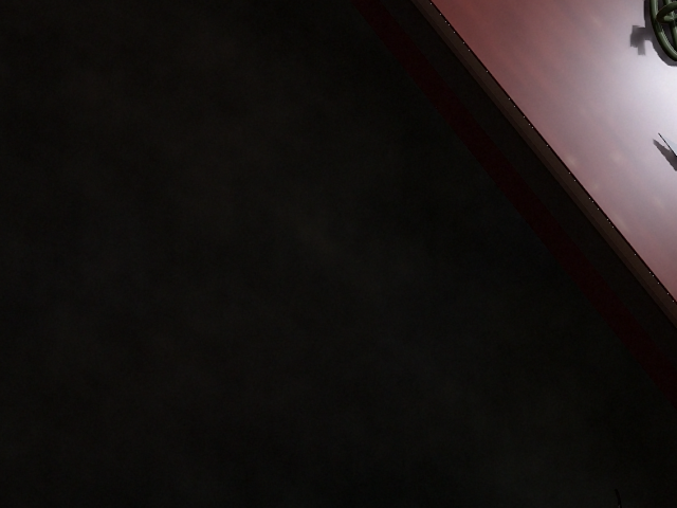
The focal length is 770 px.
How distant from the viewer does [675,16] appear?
0.853ft

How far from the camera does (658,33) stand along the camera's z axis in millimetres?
260

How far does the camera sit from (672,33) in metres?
0.260

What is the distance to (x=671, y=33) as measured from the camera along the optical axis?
0.261 metres

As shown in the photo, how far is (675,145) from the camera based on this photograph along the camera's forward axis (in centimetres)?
25.3

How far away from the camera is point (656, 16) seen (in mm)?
257

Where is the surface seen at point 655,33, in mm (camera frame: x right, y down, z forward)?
(107, -75, 261)

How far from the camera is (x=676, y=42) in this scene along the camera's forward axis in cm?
25.9

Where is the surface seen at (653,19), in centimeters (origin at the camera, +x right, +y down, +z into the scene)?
(10.6, -7.9, 26.1)

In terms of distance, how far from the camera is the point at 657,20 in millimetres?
258

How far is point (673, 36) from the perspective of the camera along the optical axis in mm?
260
